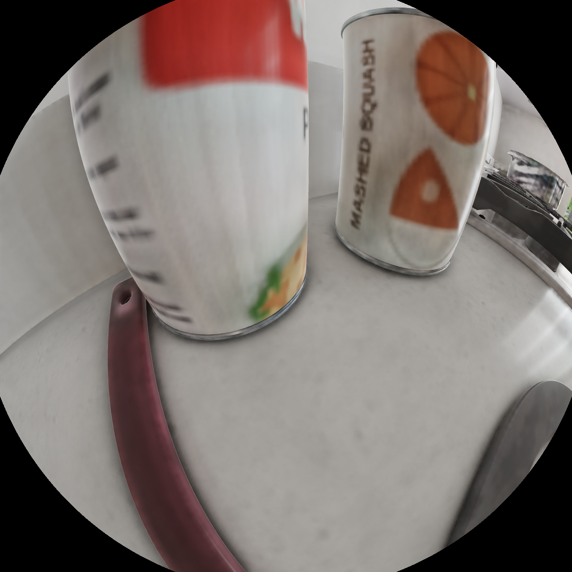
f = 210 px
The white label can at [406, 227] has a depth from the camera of 73 mm.
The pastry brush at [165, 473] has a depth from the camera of 30 mm.
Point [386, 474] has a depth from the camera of 34 mm.
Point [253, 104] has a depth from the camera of 28 mm.
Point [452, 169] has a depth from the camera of 51 mm.
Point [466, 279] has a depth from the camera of 84 mm.
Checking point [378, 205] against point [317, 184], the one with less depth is point [378, 205].
